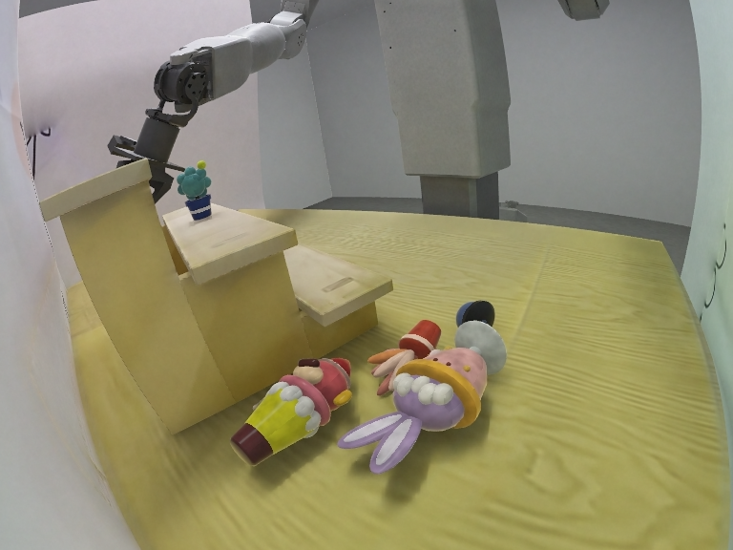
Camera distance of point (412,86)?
50.4 cm from the camera.
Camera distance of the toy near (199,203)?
25.4 cm from the camera.
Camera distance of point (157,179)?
38.4 cm from the camera.
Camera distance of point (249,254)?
16.4 cm from the camera.
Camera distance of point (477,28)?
40.2 cm from the camera.
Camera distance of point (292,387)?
16.4 cm from the camera.
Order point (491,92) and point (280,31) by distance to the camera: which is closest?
Point (491,92), I think.
